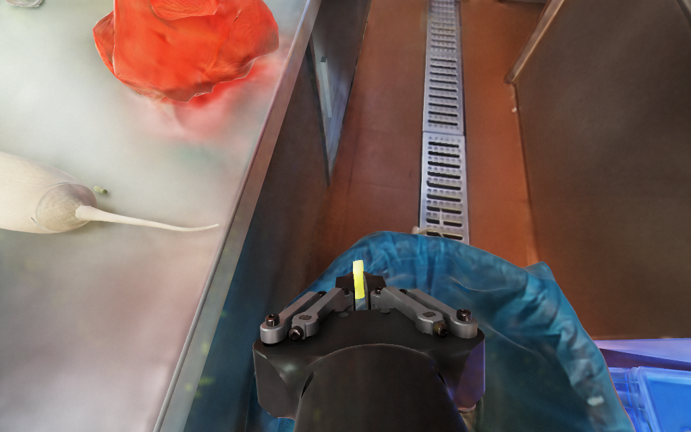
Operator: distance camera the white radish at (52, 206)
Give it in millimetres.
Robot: 217 mm.
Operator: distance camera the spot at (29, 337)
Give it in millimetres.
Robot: 223 mm.
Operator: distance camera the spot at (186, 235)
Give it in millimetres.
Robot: 258 mm.
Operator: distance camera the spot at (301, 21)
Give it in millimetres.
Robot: 392 mm.
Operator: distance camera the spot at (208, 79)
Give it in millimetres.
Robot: 303 mm.
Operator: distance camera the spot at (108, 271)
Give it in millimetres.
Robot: 245 mm.
